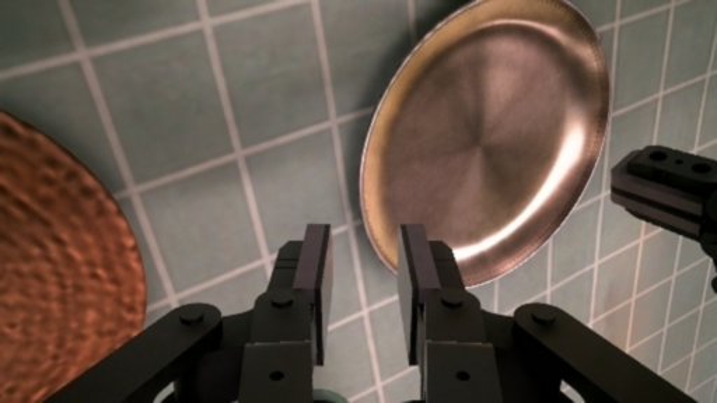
Point (583, 97): still ahead of the fingertips after they advance 19 centimetres in the direction they face? No.
fingertips to point (21, 276), forward component along the tool axis only (cm)? Roughly is fine. Don't use digits. Two centimetres.
For alignment with point (528, 154), would you move the gripper left or right? Right.
Need the left-right offset of point (21, 276) wrt the fingertips. I need it in cm. Roughly is fine. Don't use digits. Eleven centimetres to the left.
